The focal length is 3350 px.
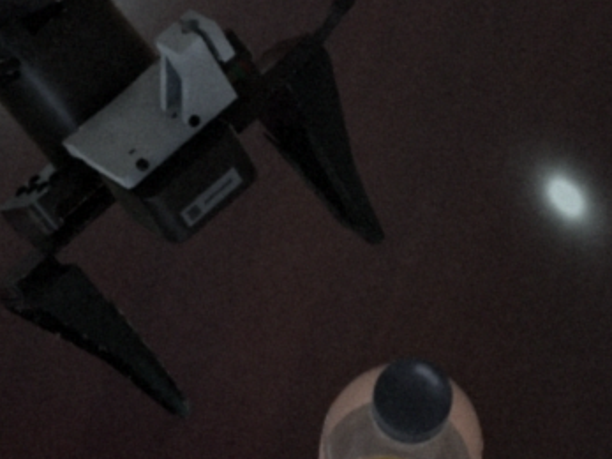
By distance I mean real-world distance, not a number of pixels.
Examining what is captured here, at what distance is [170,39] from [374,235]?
14.8 centimetres

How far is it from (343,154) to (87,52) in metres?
0.107

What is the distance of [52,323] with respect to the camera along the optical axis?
1265 mm

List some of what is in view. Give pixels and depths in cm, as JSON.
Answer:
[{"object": "dark bottle cap", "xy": [415, 398], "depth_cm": 120.8}]

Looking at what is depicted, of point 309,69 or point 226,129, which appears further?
point 309,69

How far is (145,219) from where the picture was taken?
1.176m

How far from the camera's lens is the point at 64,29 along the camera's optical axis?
1.221 metres

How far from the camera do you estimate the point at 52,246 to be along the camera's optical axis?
1.232 m

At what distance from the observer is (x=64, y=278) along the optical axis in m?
1.214

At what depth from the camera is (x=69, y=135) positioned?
1230mm

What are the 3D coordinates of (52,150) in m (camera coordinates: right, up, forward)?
(-0.094, 0.029, 1.239)

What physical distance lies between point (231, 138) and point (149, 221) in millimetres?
42

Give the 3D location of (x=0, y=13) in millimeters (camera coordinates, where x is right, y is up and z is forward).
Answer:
(-107, 76, 1177)

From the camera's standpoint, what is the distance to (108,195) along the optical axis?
4.070 ft

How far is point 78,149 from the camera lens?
3.899ft

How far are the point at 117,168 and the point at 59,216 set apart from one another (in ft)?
0.202

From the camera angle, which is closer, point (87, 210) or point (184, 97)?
point (184, 97)
